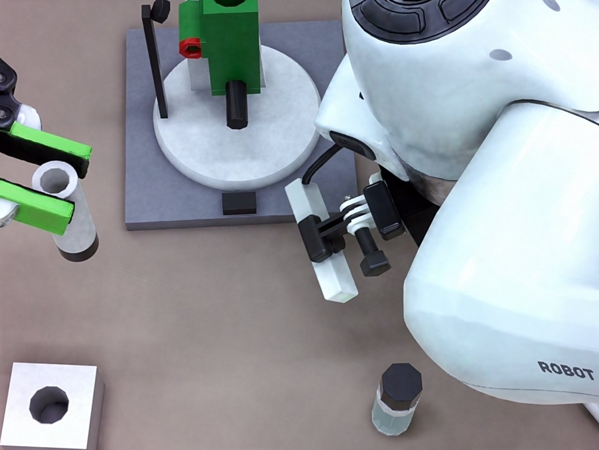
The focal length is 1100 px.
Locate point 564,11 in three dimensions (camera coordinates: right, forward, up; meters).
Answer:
(0.108, 0.448, 0.087)

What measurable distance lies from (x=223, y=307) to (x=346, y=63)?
223 mm

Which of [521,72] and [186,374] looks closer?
[521,72]

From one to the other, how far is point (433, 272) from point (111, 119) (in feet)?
1.459

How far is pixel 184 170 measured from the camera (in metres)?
0.793

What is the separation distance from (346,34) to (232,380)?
1.100ft

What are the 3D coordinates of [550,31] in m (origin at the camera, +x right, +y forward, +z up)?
(0.102, 0.444, 0.078)

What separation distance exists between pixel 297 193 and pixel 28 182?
0.242 meters

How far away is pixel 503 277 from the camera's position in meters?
0.428

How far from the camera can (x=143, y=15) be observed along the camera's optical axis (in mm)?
697

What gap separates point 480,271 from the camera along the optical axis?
1.423ft

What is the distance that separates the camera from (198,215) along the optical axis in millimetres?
784

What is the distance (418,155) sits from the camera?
54.9 centimetres

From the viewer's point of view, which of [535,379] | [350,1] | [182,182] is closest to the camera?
[535,379]

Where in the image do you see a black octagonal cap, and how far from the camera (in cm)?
(399, 384), 66.7 cm

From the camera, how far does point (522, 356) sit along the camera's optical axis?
0.424m

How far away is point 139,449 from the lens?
0.725 metres

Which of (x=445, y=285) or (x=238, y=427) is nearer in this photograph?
(x=445, y=285)

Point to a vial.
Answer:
(393, 423)
